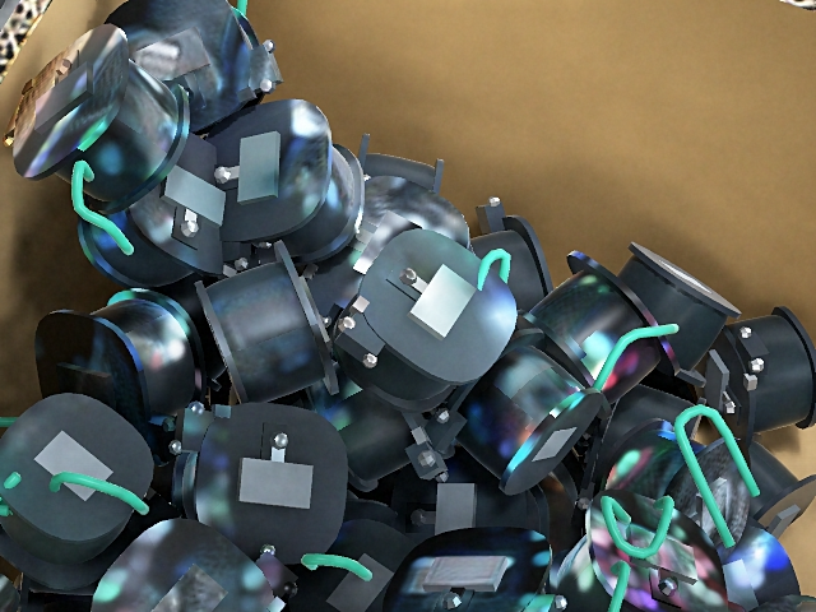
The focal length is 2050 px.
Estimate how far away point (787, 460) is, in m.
0.562
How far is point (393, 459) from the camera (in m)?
0.472
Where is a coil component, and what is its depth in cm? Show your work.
Location: (407, 320)
Opposite edges: (379, 401), (470, 252)
Apparent span = √((470 − 379)² + (401 − 252)²) = 175 px
Physical span ≈ 3.9 cm
Distance from the camera = focal length × physical span ÷ apparent span = 2050 × 3.9 ÷ 175 = 45.7 cm
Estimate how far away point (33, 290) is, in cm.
50.4
